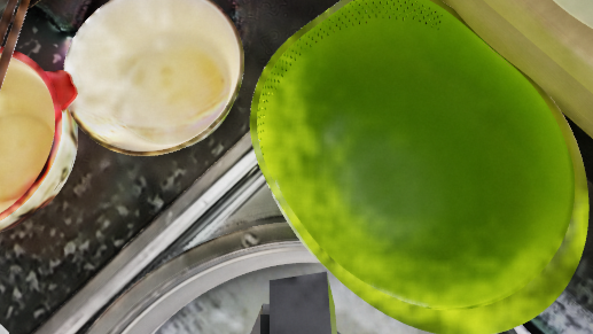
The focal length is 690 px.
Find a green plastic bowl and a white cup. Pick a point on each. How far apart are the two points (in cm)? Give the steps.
Green plastic bowl: at (486, 187), depth ≈ 48.2 cm
White cup: at (121, 56), depth ≈ 50.3 cm
Difference in the image plane ≈ 28.1 cm
Depth difference = 50.3 − 48.2 = 2.1 cm
Straight-line distance = √(difference in the image plane² + depth difference²) = √(28.1² + 2.1²) = 28.2 cm
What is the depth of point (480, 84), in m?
0.487
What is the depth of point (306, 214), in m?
0.457
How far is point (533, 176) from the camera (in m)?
0.456
